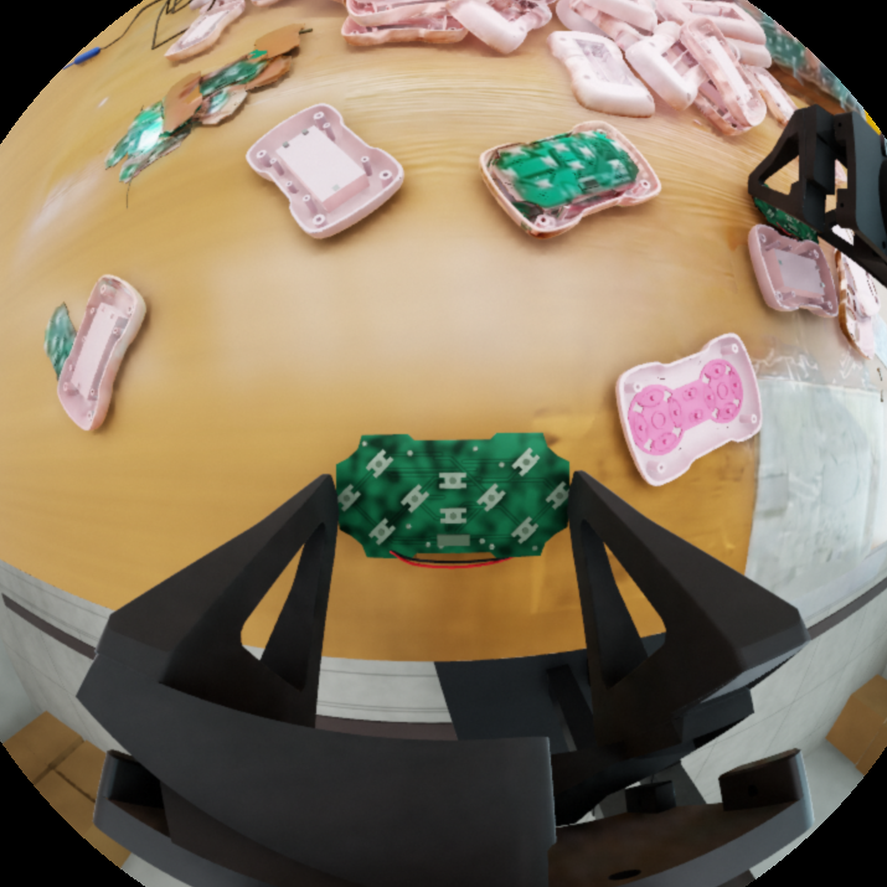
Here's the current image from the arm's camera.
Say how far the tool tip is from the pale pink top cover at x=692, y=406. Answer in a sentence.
The gap between the jaw tips and the pale pink top cover at x=692, y=406 is about 12.7 cm.
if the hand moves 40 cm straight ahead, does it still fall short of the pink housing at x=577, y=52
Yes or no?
no
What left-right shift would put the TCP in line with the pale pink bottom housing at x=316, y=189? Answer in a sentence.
Laterally, the pale pink bottom housing at x=316, y=189 lies away from the gripper tips by 6.3 cm to the left.
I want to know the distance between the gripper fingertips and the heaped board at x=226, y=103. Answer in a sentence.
The gap from the gripper tips to the heaped board at x=226, y=103 is around 28.1 cm.
